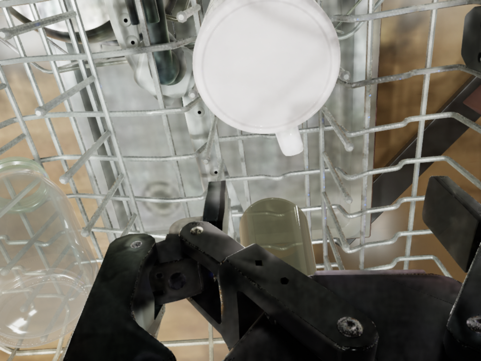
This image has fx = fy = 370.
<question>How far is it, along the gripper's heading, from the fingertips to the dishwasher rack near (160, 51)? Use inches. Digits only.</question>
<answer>5.7</answer>
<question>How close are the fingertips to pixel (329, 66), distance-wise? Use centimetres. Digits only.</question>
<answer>7.3</answer>
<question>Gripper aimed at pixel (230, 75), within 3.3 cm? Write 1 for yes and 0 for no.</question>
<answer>0</answer>
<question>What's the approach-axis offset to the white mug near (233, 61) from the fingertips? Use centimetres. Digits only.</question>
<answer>5.4</answer>
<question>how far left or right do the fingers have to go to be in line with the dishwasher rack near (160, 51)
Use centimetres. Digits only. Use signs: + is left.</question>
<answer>10.2</answer>
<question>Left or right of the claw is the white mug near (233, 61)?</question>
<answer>left</answer>
